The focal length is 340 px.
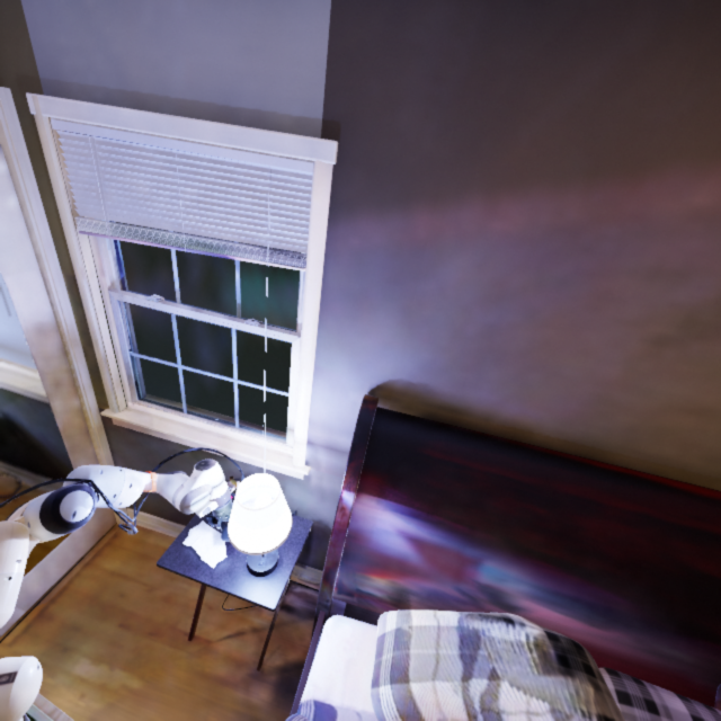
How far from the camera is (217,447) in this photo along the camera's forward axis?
1543 mm

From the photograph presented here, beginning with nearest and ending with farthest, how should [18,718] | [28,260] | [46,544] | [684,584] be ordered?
[18,718]
[684,584]
[28,260]
[46,544]

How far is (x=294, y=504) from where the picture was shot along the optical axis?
165.7cm

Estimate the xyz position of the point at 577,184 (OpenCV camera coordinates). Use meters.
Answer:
(0.546, -0.444, 0.855)

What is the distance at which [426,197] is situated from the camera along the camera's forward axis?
94.3cm

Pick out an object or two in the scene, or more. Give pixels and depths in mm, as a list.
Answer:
- table lamp (258, 539): 1087 mm

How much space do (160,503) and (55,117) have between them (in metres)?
1.788

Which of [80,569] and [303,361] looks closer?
[303,361]

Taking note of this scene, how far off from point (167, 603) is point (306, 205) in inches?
78.69

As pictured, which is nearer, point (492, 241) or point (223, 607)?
point (492, 241)

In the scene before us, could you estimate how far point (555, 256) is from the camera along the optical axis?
0.936 m

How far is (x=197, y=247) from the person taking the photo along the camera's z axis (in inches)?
45.66

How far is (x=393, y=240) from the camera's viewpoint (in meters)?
1.012

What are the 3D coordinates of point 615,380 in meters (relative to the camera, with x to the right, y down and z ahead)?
(0.788, 0.061, 1.049)

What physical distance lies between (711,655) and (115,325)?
97.72 inches

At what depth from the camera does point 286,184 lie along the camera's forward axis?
100.8cm

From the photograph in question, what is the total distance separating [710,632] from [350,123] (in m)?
1.900

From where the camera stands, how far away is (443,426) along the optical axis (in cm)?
123.0
